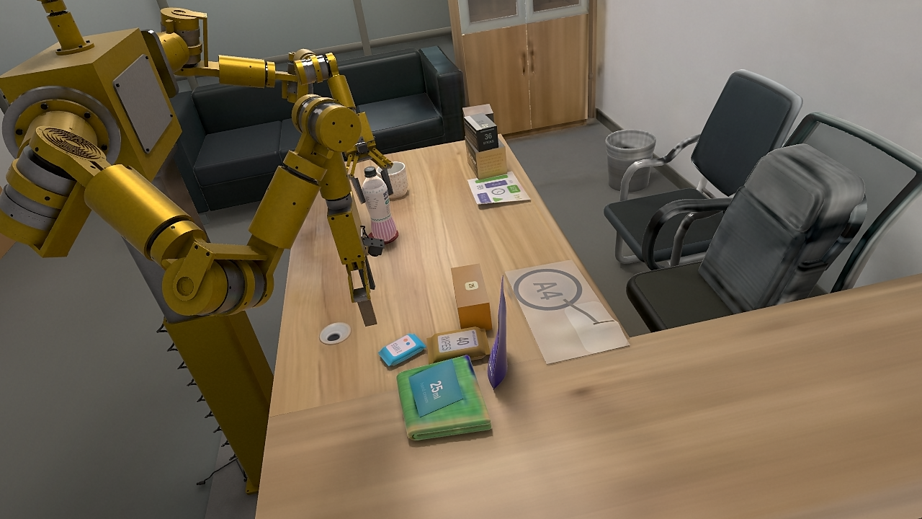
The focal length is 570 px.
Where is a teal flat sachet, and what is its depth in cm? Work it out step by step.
Position in the image: (426, 395)
Endpoints: (414, 397), (457, 378)
Span in the image = sqrt((457 - 414)**2 + (397 - 378)**2) = 47 px
Real span ~ 9.2 cm
Distance from the camera = focal length * real span / span in the image = 570 * 9.2 / 47 = 111.6 cm
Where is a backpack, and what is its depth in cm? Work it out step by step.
Position in the image: (802, 184)
Endpoints: (728, 307), (833, 160)
Span in the image = sqrt((833 - 728)**2 + (307 - 160)**2) = 181 px
Real span ~ 48.7 cm
Distance from the camera = focal length * real span / span in the image = 570 * 48.7 / 181 = 153.4 cm
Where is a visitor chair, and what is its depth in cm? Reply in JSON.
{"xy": [737, 132], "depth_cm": 214.5}
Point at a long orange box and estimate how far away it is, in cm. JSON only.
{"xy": [477, 303], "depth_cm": 122.8}
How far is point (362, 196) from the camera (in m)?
1.510
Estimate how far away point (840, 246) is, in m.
1.451
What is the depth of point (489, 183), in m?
1.839
